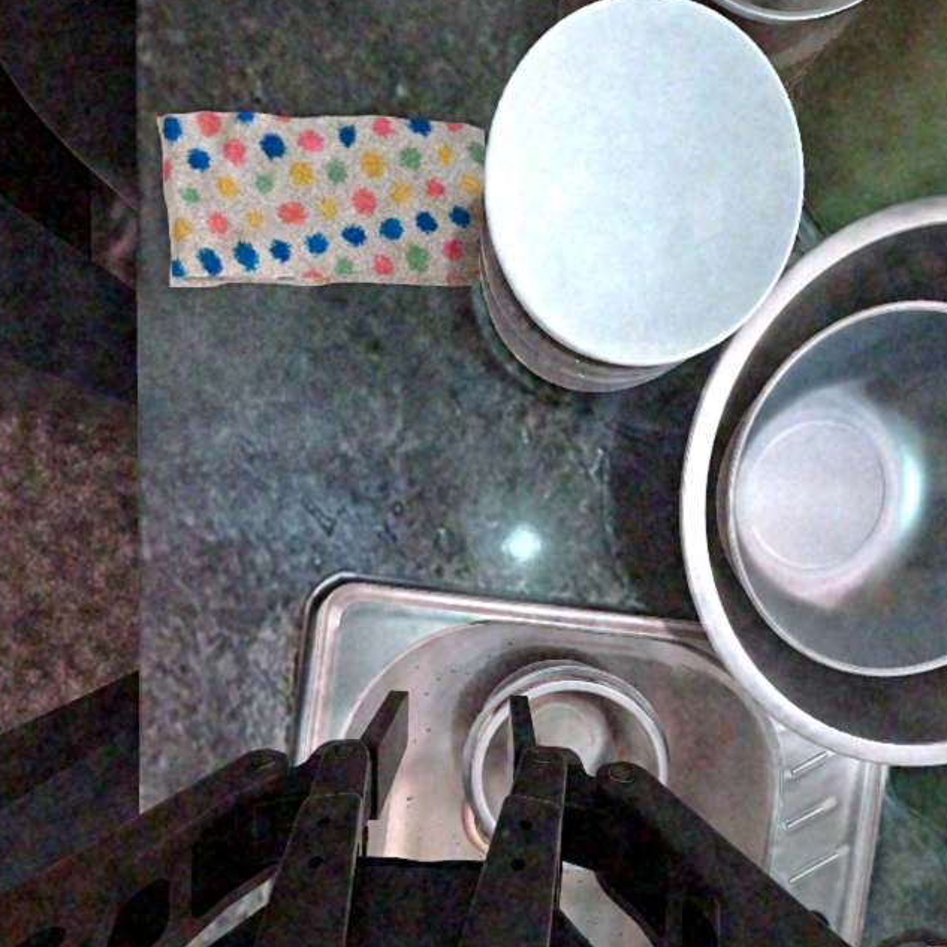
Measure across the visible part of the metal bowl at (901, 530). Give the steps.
Physical size ≈ 20.7 cm
Edges: (890, 303), (890, 676)
Apparent size = 676 - 303 = 373 px
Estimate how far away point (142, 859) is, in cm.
7.5
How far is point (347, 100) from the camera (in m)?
0.264
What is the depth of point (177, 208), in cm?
25.1
